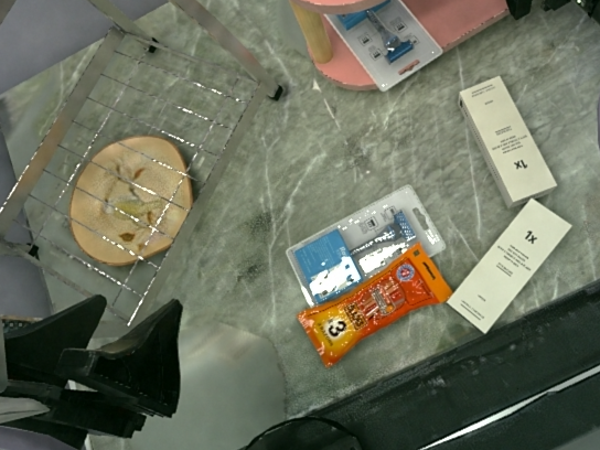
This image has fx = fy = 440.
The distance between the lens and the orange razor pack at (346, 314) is 54.6 centimetres.
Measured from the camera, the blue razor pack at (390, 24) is 61.3 centimetres away.
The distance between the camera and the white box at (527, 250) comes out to 49.3 centimetres.
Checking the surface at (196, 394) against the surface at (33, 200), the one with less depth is the surface at (196, 394).
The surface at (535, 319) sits 50.4 centimetres from the camera.
